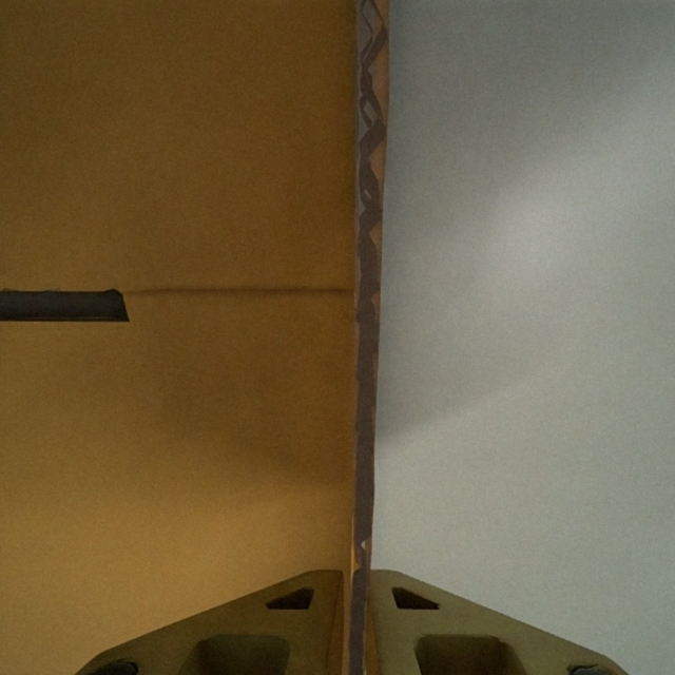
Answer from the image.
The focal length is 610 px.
Prompt: Depth estimate for the spot at pixel x=65, y=430, please.
A: 98mm
B: 55mm
Response: A: 98mm

Prompt: Could you estimate how far the spot at pixel x=334, y=598 is from the camera?
A: 51mm
B: 22mm
C: 33mm
D: 78mm
Response: D: 78mm

Prompt: How far from the camera would you say the spot at pixel x=73, y=657 is?
A: 80mm
B: 46mm
C: 138mm
D: 27mm
Response: C: 138mm

Prompt: Along the viewing direction, how far away is the spot at pixel x=116, y=261?
A: 46mm
B: 81mm
Response: B: 81mm

Prompt: Tell me the distance from the camera to the spot at pixel x=312, y=252.
A: 79mm
B: 43mm
C: 144mm
D: 24mm
Response: A: 79mm

